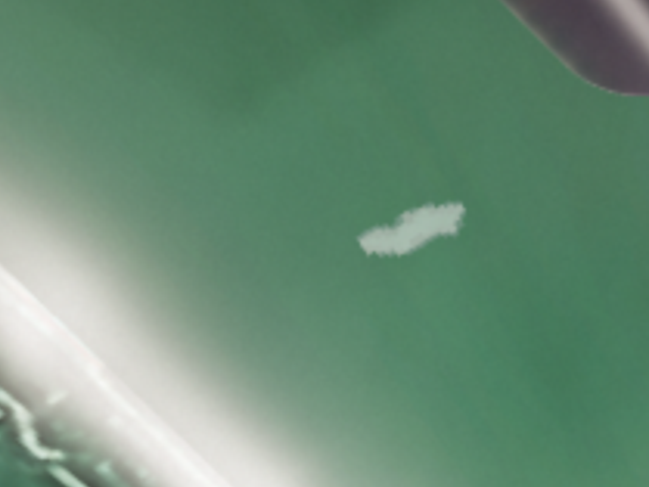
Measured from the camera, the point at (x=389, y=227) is 20.8 inches away.
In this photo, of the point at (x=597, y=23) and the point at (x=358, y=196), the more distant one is the point at (x=358, y=196).
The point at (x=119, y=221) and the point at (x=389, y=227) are 3.0 inches apart.
